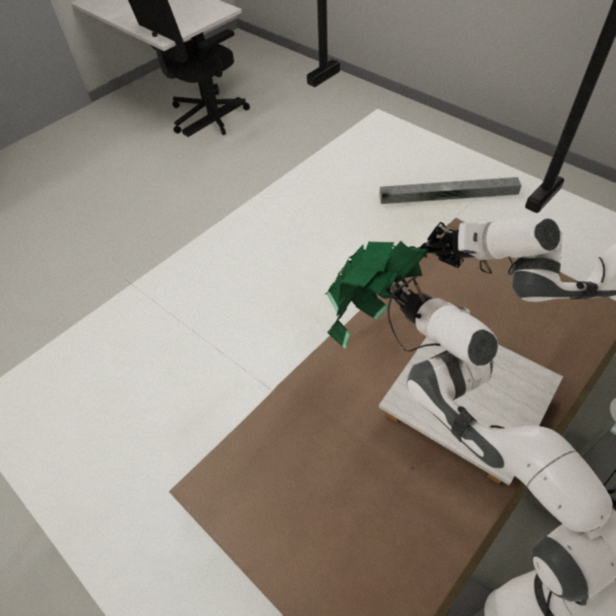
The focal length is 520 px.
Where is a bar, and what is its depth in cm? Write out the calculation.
Location: (515, 186)
Opposite edges: (379, 195), (521, 185)
Size in pixels = √((521 - 379)² + (195 - 185)²) = 142 px
Real size ≈ 62.6 cm
Distance = focal length × real size / size in pixels = 520 × 62.6 / 142 = 229.2 cm
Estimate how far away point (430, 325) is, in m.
1.095
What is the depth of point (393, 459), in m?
1.620
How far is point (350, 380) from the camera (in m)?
1.797
